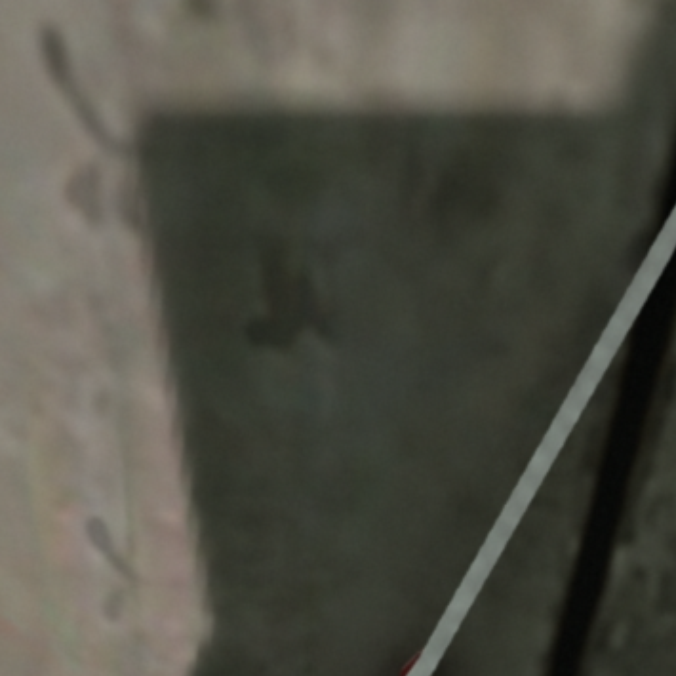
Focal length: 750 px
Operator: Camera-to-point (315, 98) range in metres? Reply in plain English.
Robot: 0.065 m from the camera.
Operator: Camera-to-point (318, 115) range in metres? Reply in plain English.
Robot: 0.065 m from the camera.
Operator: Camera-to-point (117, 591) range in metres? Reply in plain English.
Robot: 0.084 m from the camera.
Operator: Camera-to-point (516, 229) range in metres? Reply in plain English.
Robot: 0.066 m from the camera.
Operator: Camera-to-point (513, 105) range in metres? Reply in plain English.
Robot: 0.063 m from the camera.
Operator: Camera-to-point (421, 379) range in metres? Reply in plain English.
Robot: 0.071 m from the camera.
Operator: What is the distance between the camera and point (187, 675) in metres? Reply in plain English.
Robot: The camera is 0.087 m from point (187, 675).
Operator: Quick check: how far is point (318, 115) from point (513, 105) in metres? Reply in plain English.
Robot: Just about 0.016 m.
